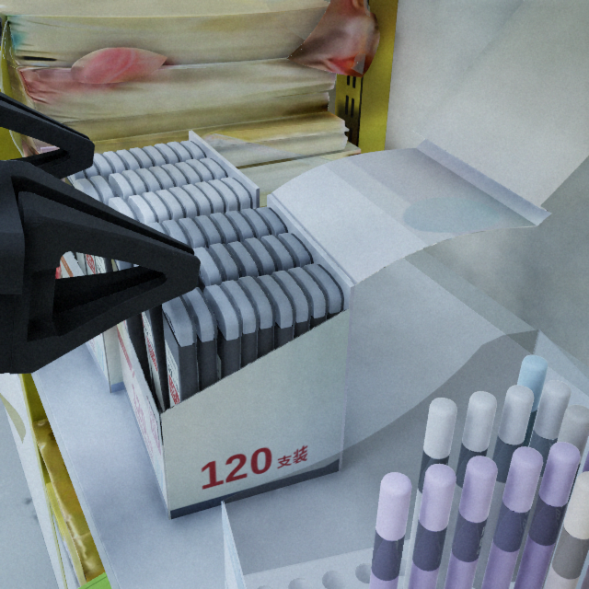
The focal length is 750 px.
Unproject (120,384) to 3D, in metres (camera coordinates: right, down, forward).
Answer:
(-0.105, 0.054, 0.456)

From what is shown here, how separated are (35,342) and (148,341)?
0.368 ft

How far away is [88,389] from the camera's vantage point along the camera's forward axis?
1.507 feet

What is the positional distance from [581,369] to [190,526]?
0.278 metres

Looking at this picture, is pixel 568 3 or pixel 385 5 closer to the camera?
pixel 568 3

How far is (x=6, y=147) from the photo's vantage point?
1.647 ft

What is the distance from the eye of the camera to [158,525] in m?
0.371

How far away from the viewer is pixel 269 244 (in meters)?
0.384

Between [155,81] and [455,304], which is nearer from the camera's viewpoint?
[155,81]

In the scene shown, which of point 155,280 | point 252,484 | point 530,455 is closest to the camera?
point 530,455

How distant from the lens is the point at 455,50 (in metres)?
0.541

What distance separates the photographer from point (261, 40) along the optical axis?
1.830 feet

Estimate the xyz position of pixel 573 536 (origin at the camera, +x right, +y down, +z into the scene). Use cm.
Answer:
(8.2, 7.1, 22.1)

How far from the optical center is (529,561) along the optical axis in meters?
0.246

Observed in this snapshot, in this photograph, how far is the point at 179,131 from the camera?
0.542 metres

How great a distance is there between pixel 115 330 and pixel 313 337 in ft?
0.464

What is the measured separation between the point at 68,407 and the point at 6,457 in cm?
88.8
